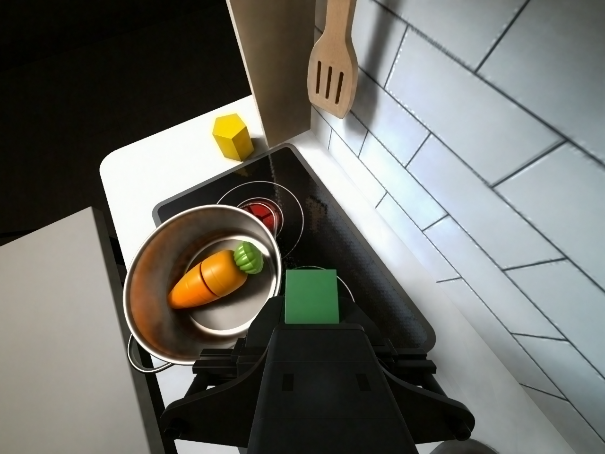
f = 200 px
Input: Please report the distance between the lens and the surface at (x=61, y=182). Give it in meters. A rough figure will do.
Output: Somewhere near 0.92 m.
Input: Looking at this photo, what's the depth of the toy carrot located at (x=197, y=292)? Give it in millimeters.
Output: Maybe 170 mm.
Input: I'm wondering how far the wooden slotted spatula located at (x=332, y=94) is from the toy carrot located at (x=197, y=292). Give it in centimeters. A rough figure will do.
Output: Roughly 19 cm in a straight line.
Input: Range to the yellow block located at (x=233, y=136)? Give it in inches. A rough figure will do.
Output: It's 9 in away.
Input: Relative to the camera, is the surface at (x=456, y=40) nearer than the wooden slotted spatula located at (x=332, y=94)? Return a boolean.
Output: True
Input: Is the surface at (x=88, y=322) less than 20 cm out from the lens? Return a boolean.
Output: False
